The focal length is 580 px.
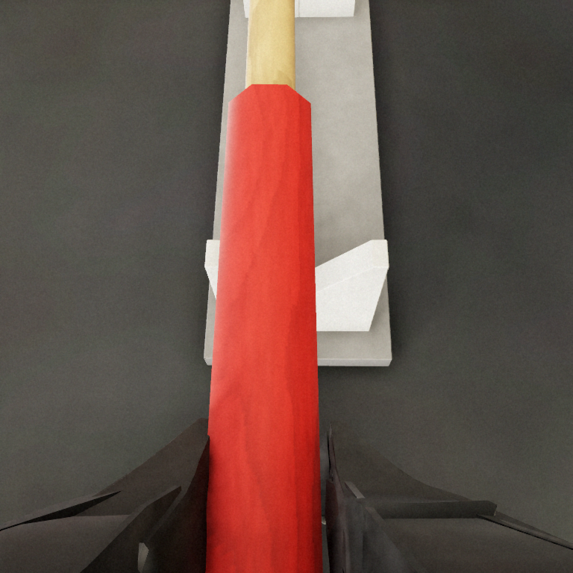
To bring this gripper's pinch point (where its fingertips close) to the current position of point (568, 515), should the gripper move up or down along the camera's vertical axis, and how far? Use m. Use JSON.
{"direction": "down", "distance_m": 0.019}

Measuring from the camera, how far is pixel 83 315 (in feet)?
0.48

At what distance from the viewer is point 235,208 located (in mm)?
85

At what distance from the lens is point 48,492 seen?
0.13 meters

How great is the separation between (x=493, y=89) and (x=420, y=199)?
47 mm

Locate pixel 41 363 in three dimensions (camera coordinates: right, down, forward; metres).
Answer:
(-0.060, 0.019, 0.142)

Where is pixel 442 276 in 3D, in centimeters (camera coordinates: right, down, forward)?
(4.0, -0.3, 14.9)

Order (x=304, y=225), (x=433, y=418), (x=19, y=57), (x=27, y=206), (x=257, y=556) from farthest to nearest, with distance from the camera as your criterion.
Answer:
1. (x=19, y=57)
2. (x=27, y=206)
3. (x=433, y=418)
4. (x=304, y=225)
5. (x=257, y=556)

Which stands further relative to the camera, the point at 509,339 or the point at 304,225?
the point at 509,339

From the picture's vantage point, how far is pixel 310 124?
0.10 meters

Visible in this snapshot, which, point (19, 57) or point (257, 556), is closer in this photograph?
point (257, 556)

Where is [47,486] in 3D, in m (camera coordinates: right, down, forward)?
(-0.054, 0.045, 0.130)

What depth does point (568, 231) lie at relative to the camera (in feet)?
0.50

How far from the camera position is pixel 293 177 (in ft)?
0.28

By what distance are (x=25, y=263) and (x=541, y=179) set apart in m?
0.14

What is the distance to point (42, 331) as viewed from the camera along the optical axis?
14.5 centimetres

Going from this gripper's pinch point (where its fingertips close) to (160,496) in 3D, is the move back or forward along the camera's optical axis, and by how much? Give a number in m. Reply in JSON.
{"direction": "back", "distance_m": 0.027}

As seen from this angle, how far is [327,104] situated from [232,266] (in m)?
0.10

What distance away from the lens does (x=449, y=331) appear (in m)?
0.14

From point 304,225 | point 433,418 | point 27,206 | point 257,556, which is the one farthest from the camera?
point 27,206

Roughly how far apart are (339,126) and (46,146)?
0.09m

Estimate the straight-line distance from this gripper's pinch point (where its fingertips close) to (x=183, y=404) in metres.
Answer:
0.06

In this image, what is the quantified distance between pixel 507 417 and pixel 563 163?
7.6 cm

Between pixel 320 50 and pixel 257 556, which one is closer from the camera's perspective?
pixel 257 556

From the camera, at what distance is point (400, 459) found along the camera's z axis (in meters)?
0.13

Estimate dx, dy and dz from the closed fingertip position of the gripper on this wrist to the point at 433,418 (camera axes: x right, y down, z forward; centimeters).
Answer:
(3.7, 0.0, 5.5)

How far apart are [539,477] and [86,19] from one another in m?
0.19
